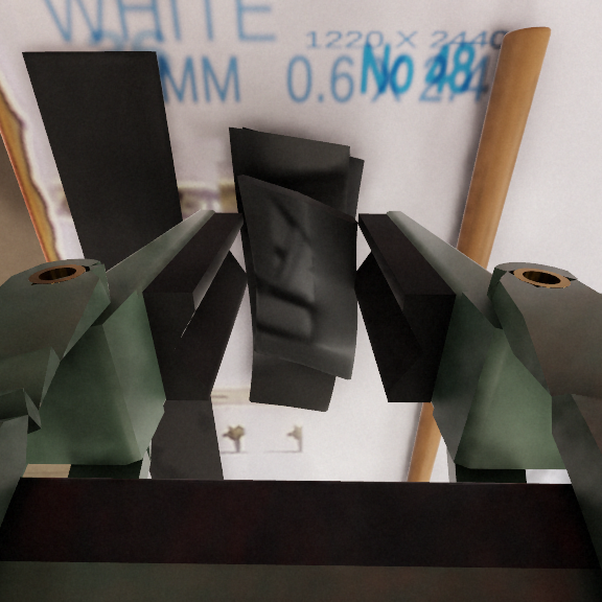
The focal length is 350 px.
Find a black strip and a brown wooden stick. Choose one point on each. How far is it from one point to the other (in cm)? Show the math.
Black strip: at (118, 208), depth ≈ 11.6 cm
Brown wooden stick: at (510, 115), depth ≈ 9.7 cm
Gap across the image ≈ 12.0 cm
Depth gap = 11.6 − 9.7 = 1.9 cm
Straight-line distance = √(gap across the image² + depth gap²) = √(12.0² + 1.9²) = 12.1 cm
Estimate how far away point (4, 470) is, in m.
0.022
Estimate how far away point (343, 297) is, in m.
0.107
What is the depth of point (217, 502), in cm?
2.3
